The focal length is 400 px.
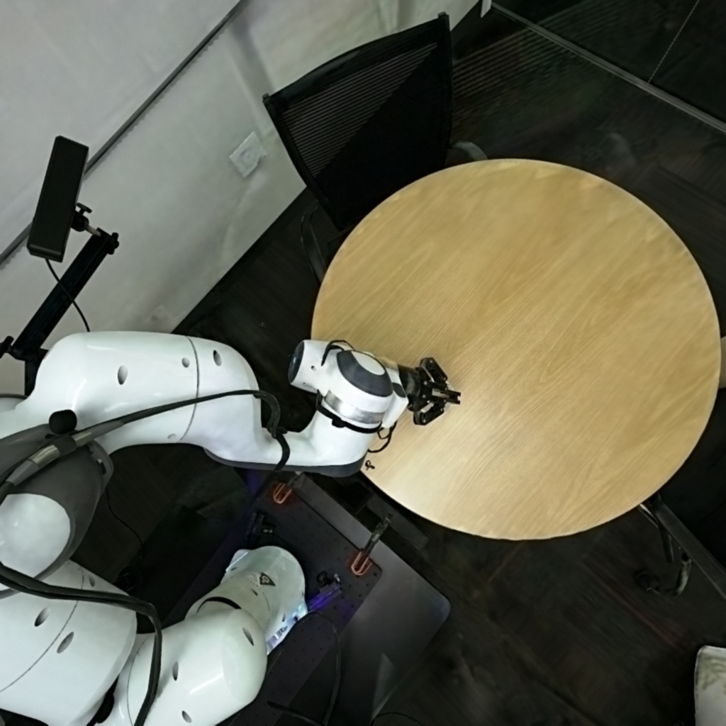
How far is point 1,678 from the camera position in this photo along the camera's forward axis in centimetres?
31.4

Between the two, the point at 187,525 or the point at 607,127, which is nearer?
the point at 187,525

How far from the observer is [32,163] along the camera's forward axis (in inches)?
38.43

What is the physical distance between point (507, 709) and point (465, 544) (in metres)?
0.554

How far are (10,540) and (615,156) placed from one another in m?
2.214

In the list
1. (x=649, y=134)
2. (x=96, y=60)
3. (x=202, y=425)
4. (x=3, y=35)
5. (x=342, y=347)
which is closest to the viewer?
(x=202, y=425)

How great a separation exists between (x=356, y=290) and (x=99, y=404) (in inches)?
29.74

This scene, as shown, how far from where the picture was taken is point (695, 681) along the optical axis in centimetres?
132.7

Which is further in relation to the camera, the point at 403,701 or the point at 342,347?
the point at 403,701

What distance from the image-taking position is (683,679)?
1.344m

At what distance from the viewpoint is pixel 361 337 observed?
3.258 ft

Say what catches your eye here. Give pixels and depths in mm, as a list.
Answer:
- chair [376, 114]: 1040 mm

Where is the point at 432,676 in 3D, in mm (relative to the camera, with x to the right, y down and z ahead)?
(255, 1155, 1467)

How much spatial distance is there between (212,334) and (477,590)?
1.560 meters

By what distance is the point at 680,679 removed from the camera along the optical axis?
4.413 ft

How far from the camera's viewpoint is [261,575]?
27.52 inches

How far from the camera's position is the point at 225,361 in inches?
15.69

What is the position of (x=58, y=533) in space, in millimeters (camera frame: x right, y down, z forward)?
(-209, 117, 273)
